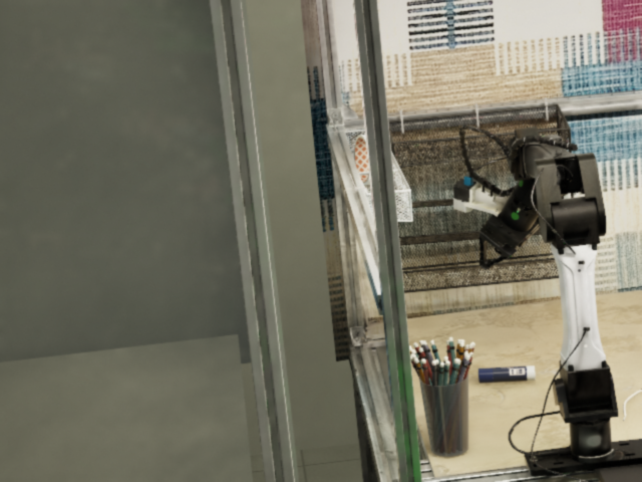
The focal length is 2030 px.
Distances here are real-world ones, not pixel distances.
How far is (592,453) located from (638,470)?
7.3 cm

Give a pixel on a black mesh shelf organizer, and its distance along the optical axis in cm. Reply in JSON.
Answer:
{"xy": [562, 130], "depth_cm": 360.0}

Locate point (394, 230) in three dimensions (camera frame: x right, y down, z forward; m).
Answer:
(0.098, -0.014, 2.697)

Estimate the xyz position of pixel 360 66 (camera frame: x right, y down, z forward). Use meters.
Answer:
(0.051, -0.226, 2.626)

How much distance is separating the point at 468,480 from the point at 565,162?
51.3 centimetres

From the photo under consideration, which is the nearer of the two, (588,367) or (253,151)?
(253,151)

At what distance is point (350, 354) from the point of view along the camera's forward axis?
12.488ft

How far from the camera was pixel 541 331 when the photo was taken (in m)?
3.676

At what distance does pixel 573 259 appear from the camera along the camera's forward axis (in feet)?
9.896

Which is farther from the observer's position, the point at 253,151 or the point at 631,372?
the point at 631,372

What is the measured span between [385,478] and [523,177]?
1.744 ft

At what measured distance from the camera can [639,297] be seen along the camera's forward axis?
379.5 cm

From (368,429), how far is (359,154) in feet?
1.554

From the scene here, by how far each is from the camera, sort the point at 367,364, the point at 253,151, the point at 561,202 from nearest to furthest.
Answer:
the point at 253,151, the point at 561,202, the point at 367,364

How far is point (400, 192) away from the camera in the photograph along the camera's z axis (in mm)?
3254

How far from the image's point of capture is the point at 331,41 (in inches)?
143.99

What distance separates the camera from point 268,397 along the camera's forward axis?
107.02 inches

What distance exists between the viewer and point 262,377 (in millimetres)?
2696
